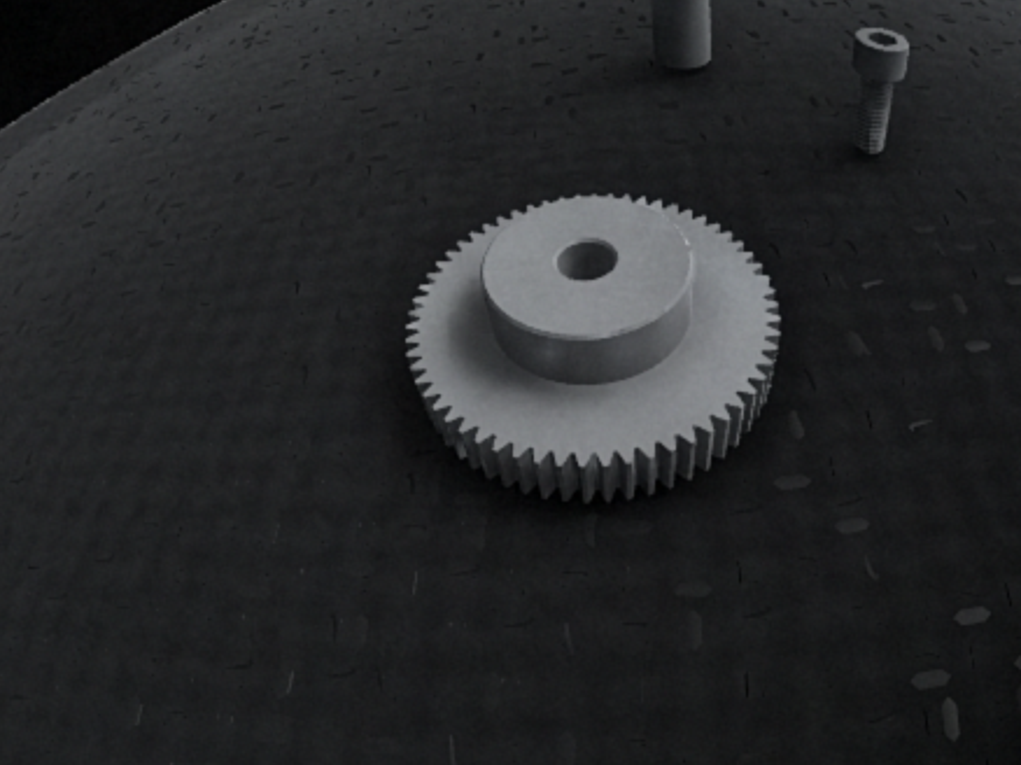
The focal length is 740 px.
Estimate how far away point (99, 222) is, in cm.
19.9
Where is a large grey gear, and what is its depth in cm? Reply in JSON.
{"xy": [581, 302], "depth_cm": 10.7}
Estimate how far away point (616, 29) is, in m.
0.210
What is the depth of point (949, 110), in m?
0.159
